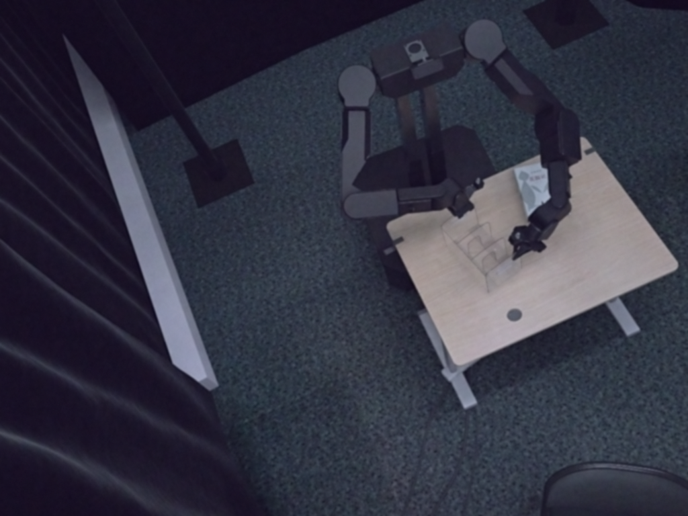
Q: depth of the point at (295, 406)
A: 10 feet.
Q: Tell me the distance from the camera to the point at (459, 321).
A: 7 feet.
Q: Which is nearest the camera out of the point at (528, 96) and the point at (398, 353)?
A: The point at (528, 96).
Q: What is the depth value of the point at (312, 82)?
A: 12 feet.
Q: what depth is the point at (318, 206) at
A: 11 feet.
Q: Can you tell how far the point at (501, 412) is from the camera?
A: 9 feet.
